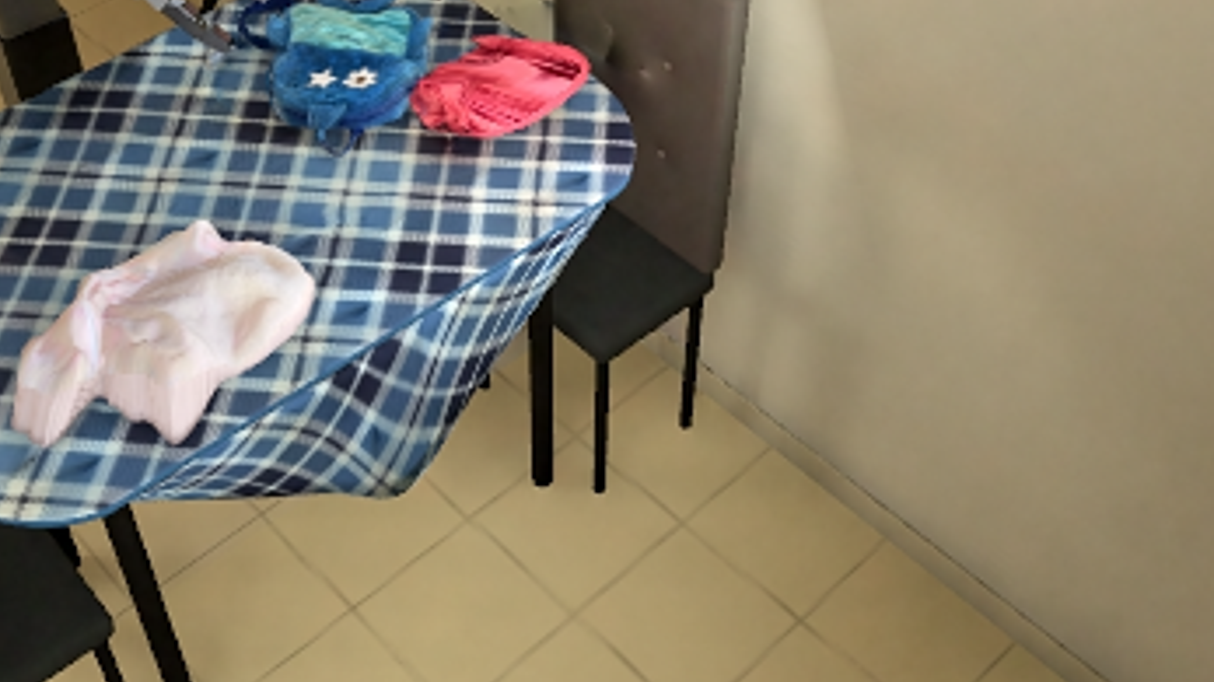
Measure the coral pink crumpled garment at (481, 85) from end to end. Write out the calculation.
Actual size ~ 27.5 cm
Edges: (416, 85), (580, 85)
Size in the image = 580 - 416 = 164 px
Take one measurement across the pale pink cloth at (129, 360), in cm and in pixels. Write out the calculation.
Actual size ~ 42.9 cm
Edges: (42, 445), (254, 241)
Size in the image = sqrt((254 - 42)**2 + (445 - 241)**2) = 294 px
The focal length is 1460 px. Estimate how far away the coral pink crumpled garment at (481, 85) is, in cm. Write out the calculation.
Depth = focal length * actual size / size in the image = 1460 * 27.5 / 164 = 244.8 cm
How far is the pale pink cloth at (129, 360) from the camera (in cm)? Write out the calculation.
Depth = focal length * actual size / size in the image = 1460 * 42.9 / 294 = 213.0 cm
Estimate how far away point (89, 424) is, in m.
1.950
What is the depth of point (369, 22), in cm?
251.5
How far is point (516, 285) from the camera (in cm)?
221.6
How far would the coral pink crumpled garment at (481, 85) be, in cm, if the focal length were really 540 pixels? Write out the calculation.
Depth = focal length * actual size / size in the image = 540 * 27.5 / 164 = 90.5 cm
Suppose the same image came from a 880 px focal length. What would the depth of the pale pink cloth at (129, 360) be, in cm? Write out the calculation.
Depth = focal length * actual size / size in the image = 880 * 42.9 / 294 = 128.4 cm
